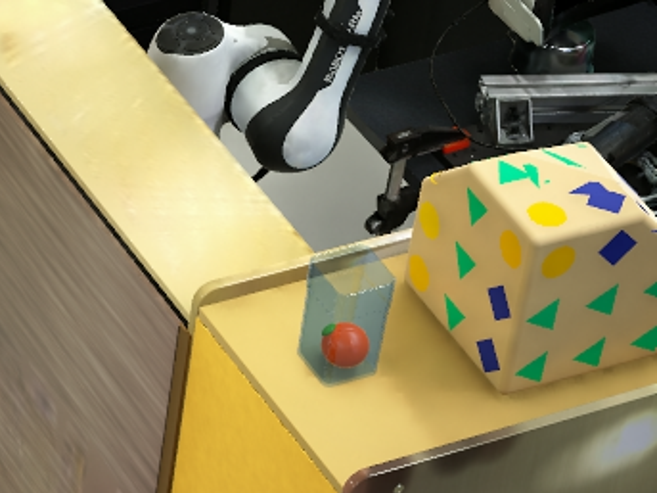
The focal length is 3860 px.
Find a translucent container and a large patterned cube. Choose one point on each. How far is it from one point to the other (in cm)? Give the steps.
Translucent container: pixel (347, 288), depth ~ 340.6 cm
Large patterned cube: pixel (529, 304), depth ~ 333.9 cm
Gap across the image ~ 15.5 cm
Depth gap = 340.6 - 333.9 = 6.7 cm
Straight-line distance = sqrt(gap across the image**2 + depth gap**2) = sqrt(15.5**2 + 6.7**2) = 16.9 cm
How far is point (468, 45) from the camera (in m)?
5.369
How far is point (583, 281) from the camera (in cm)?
335.4
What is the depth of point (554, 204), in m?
3.336
